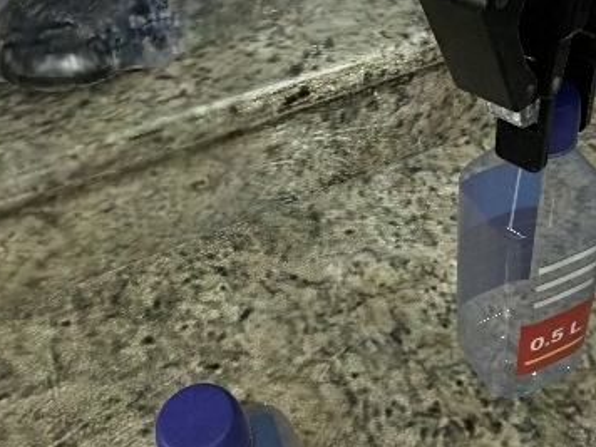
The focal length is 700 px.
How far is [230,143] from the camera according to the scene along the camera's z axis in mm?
512

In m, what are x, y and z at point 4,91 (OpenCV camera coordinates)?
(-0.207, -0.095, 0.528)

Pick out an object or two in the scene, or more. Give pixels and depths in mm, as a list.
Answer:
- blue capped water bottle (534, 327): 331 mm
- dark plastic wrapped packet (62, 25): 515 mm

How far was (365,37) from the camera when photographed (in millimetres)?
515

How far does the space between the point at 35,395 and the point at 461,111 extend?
378mm

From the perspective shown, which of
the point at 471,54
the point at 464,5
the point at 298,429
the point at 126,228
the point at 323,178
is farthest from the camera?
the point at 323,178

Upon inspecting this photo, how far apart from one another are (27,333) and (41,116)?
0.152m

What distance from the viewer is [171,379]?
47.4 centimetres

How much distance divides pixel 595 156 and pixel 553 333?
26.9 centimetres

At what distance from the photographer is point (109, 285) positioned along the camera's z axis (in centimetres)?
54.0

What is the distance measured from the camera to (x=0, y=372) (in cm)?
50.0

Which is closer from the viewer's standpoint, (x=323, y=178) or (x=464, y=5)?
(x=464, y=5)

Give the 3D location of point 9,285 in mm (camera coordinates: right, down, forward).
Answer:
(-201, 43, 525)

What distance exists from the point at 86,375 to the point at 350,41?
29.6 centimetres

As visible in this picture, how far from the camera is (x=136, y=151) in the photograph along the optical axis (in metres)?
0.474

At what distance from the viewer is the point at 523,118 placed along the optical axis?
0.251 m

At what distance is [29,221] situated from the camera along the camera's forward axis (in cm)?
49.6
